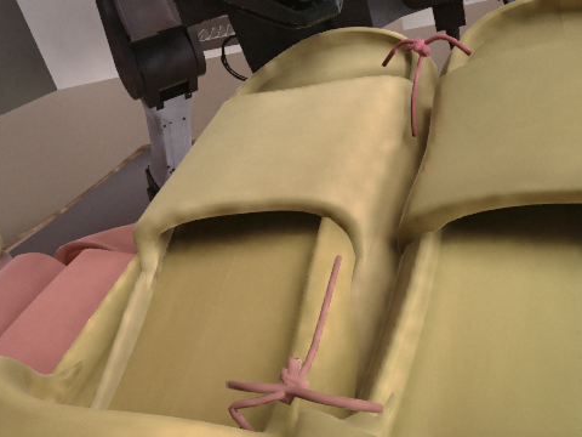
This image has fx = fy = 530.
Query: Find the depth of the point at (103, 426).
Result: approx. 85 mm
Query: Could you work out the distance between the point at (462, 228) and the point at (103, 426)?
Result: approx. 105 mm
Query: Which is nearest the camera out of the point at (462, 228) and the point at (73, 427)?
Result: the point at (73, 427)
Query: Say how far the point at (73, 427) is from the point at (491, 265).
Result: approx. 104 mm
